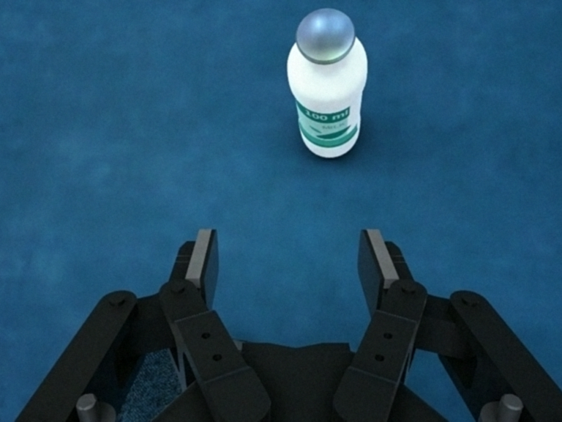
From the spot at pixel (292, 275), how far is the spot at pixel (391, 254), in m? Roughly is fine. 0.12 m or so.
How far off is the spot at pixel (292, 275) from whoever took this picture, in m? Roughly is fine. Around 0.30 m.
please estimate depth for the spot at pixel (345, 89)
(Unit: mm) 214 mm, roughly.
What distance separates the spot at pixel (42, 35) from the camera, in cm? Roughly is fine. Depth: 35 cm.
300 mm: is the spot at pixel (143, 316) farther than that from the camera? no
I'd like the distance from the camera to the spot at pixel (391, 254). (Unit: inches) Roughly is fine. That's 7 in.
